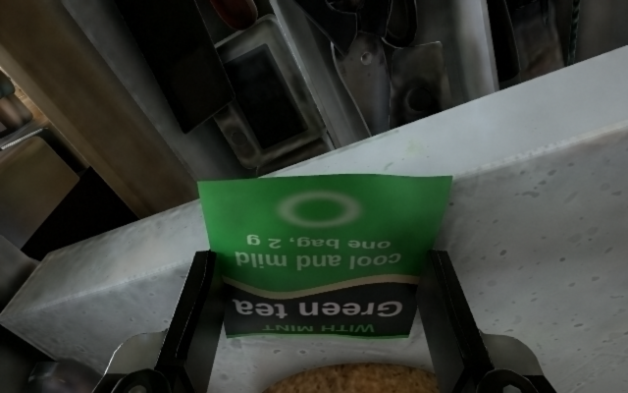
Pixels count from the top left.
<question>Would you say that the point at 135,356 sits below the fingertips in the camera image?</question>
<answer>yes</answer>
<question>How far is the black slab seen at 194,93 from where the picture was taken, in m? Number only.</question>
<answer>0.223</answer>
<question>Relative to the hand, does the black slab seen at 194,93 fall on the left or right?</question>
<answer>left</answer>
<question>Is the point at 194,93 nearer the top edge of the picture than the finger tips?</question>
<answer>yes</answer>
